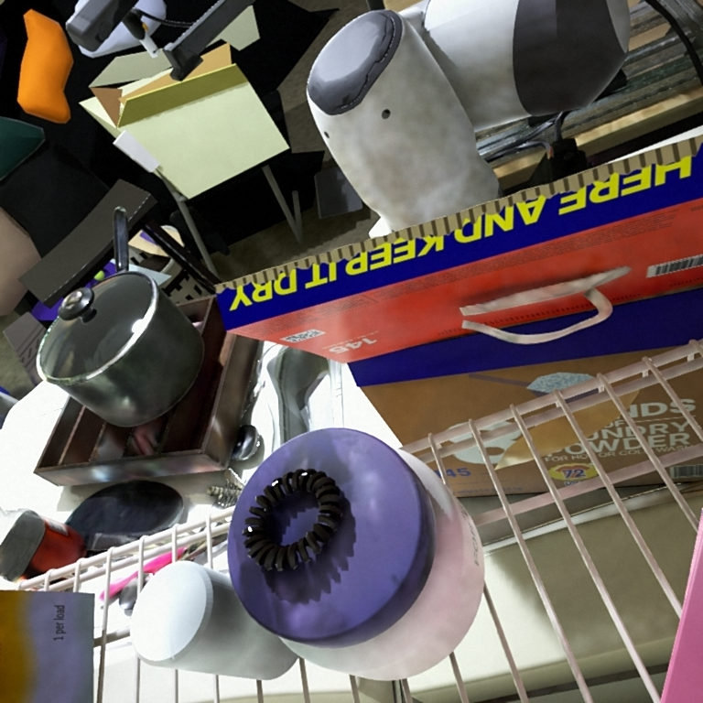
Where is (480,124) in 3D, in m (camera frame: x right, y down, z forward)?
(0.091, -0.161, 0.419)

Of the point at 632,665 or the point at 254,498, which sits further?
the point at 632,665

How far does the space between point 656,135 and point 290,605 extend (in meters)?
1.156

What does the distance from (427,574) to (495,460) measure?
1.144 feet

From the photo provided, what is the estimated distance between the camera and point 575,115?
1.034 meters

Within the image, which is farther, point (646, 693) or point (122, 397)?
point (122, 397)

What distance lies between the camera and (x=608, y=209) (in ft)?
0.800

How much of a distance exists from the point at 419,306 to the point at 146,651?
0.214m

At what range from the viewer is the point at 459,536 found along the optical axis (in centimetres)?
25.5

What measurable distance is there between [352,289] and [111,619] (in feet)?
2.161

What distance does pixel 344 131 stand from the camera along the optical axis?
349 millimetres

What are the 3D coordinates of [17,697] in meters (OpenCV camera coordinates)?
(-0.162, 0.168, 0.286)

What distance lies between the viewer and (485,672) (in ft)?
1.584

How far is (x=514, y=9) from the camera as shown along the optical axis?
0.355m

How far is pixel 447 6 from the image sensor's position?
1.261ft

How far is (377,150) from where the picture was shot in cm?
35.1

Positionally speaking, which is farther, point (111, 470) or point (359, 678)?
point (111, 470)
